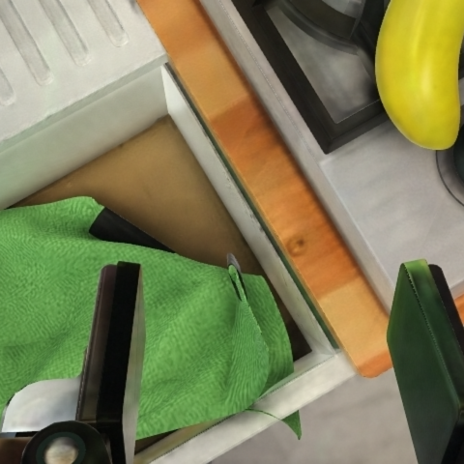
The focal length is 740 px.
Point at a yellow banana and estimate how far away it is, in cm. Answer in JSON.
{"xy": [425, 95], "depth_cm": 25.1}
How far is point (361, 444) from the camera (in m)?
0.848
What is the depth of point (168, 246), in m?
0.395
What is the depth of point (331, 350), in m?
0.313
